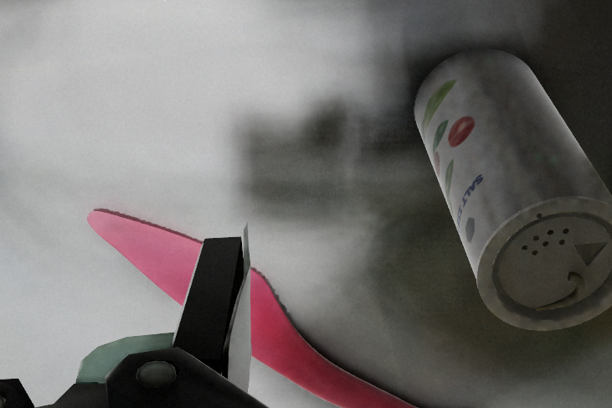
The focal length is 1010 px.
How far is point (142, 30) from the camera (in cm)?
31.5
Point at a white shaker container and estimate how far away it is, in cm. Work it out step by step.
Position in the image: (523, 139)
Edge pixels: (437, 179), (565, 121)
Apparent size = √((565 − 437)² + (179 − 121)²) = 141 px
Real size ≈ 3.9 cm
Distance = focal length × real size / apparent size = 1010 × 3.9 / 141 = 27.9 cm
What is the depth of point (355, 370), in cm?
39.0
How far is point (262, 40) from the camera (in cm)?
31.6
